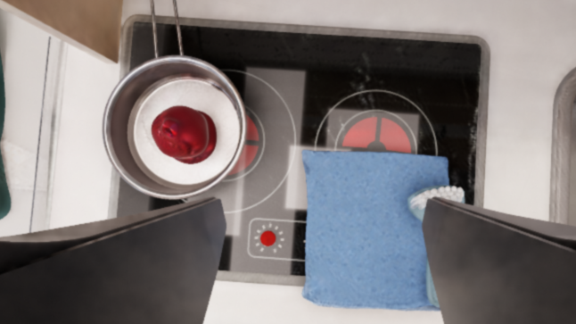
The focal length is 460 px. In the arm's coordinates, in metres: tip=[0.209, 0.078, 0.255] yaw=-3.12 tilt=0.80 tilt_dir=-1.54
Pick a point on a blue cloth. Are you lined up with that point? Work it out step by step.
Blue cloth: pixel (361, 191)
Spot straight below the gripper: (328, 195)
Error right in the image: about 0.025 m
Error up in the image: about 0.002 m
Image right, in the arm's axes = (cos(yaw), sin(yaw)) = (cos(-3.12), sin(-3.12)) = (-1.000, -0.022)
Image up, in the arm's axes = (-sin(yaw), cos(yaw)) = (0.022, -1.000)
Move = error right * image right + error up * image up = 0.025 * (-1.000, -0.022) + 0.002 * (0.022, -1.000) = (-0.025, -0.003) m
Target = tip + move = (0.209, 0.078) + (-0.025, -0.003) = (0.184, 0.075) m
Length of the move = sqrt((-0.025)^2 + (-0.003)^2) = 0.025 m
Lined up (within 0.02 m)? 0.025 >= 0.02, so no
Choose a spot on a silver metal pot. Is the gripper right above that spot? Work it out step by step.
Silver metal pot: pixel (126, 117)
Spot straight below the gripper: (328, 195)
Error right in the image: about -0.149 m
Error up in the image: about 0.057 m
Image right, in the arm's axes = (cos(yaw), sin(yaw)) = (cos(-3.12), sin(-3.12)) = (-1.000, -0.022)
Image up, in the arm's axes = (-sin(yaw), cos(yaw)) = (0.022, -1.000)
Move = error right * image right + error up * image up = -0.149 * (-1.000, -0.022) + 0.057 * (0.022, -1.000) = (0.150, -0.054) m
Target = tip + move = (0.209, 0.078) + (0.150, -0.054) = (0.359, 0.024) m
Length of the move = sqrt(0.150^2 + (-0.054)^2) = 0.159 m
Lined up (within 0.02 m)? 0.159 >= 0.02, so no
